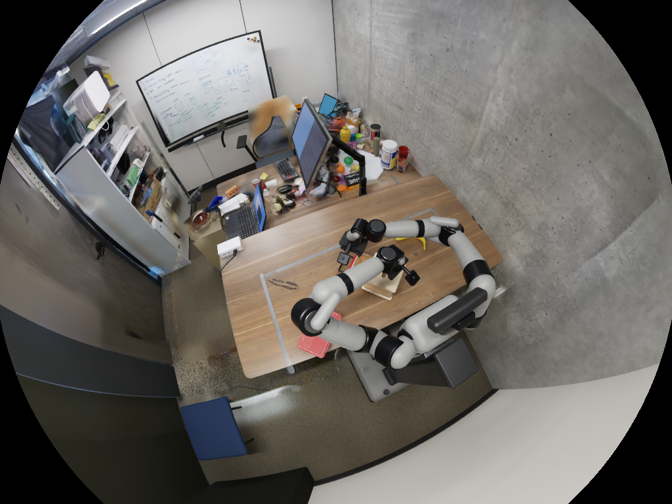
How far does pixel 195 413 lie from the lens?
3.677ft

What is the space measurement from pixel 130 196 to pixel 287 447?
92.03 inches

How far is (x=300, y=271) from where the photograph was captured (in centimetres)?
115.4

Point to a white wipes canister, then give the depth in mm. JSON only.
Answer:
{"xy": [386, 151], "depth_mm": 1541}

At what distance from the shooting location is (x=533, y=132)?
0.659m

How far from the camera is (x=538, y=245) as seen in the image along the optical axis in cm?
85.4

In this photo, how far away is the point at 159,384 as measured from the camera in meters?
1.354

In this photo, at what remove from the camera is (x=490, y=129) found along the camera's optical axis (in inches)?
34.80

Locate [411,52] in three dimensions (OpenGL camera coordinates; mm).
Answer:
(483, 1269, -1072)

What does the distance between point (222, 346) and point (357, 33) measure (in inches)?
117.81

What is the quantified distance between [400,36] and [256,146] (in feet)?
5.514

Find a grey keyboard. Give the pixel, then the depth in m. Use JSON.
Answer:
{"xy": [292, 173], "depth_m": 1.675}

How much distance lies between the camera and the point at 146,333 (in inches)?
58.77

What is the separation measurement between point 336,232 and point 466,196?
2.738ft

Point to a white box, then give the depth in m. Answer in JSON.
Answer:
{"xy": [236, 245], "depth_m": 1.192}

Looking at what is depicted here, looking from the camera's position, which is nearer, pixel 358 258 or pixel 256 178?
pixel 358 258

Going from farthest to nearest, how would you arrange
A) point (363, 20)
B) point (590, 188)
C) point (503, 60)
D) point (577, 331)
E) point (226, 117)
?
point (226, 117) → point (363, 20) → point (577, 331) → point (503, 60) → point (590, 188)

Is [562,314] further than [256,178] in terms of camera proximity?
No

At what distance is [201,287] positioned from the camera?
6.800 feet

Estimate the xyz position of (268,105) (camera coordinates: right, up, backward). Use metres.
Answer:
(-0.658, 1.429, -1.943)
